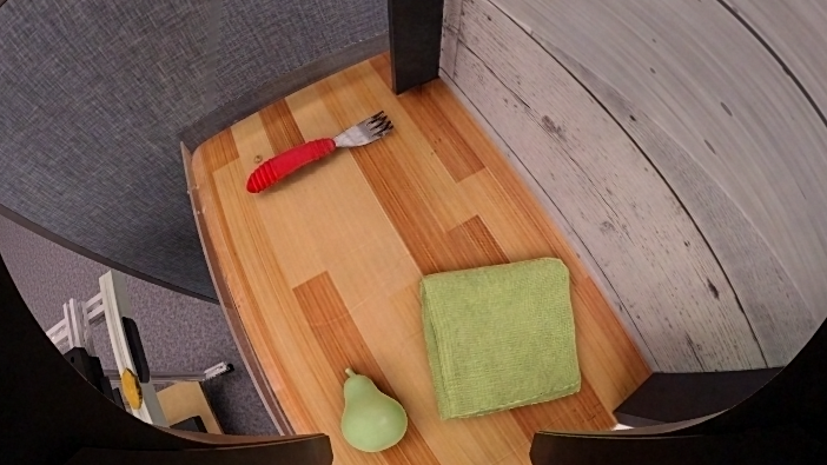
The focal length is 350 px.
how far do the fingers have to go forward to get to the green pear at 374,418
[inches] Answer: 3.0 in.
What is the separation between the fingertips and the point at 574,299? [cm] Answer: 18.9 cm.
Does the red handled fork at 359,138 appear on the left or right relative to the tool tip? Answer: Left.
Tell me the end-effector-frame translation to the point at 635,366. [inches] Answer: Right 6.4 in, then down 2.8 in, then forward 4.7 in.
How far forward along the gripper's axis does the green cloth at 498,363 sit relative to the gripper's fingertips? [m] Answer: 0.120 m.
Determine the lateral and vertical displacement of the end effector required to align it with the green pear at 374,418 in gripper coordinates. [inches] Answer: Left 1.2 in, then down 2.4 in.
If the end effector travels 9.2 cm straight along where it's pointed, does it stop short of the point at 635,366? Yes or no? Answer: Yes.
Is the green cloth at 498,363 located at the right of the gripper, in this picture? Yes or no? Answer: Yes.
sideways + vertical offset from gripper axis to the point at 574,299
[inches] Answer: Right 4.4 in, then down 0.8 in.
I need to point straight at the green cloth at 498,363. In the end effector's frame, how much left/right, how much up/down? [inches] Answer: Right 1.9 in, then down 2.0 in.
